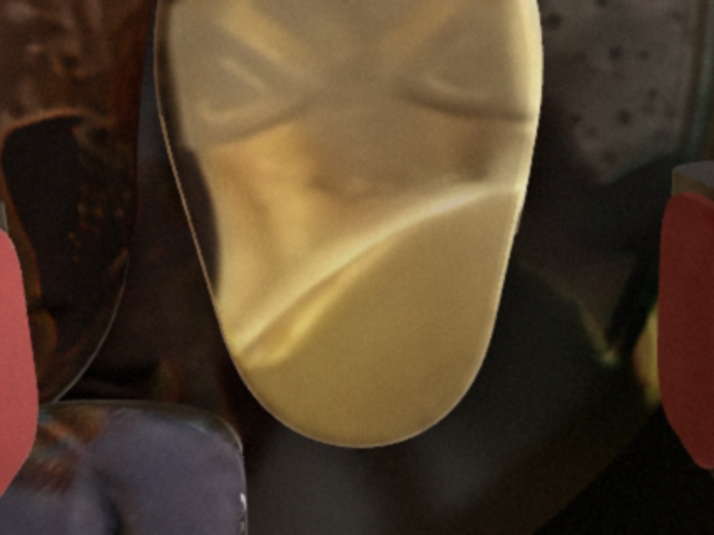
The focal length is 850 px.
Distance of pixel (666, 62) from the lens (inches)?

About 9.0 inches.

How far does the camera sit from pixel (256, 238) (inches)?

Somewhere near 7.9 inches.

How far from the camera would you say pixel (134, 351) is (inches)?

The camera is 9.7 inches from pixel (134, 351).

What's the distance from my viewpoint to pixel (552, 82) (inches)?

Close to 9.0 inches.

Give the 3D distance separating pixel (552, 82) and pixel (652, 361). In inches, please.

They're about 3.4 inches apart.

